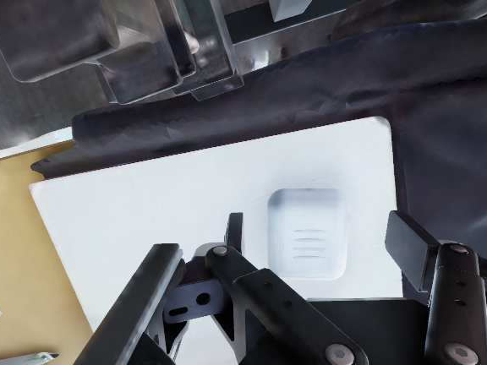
Compared to 2 centimeters, is the small block located at column 307, row 220 wider?
Answer: Yes.
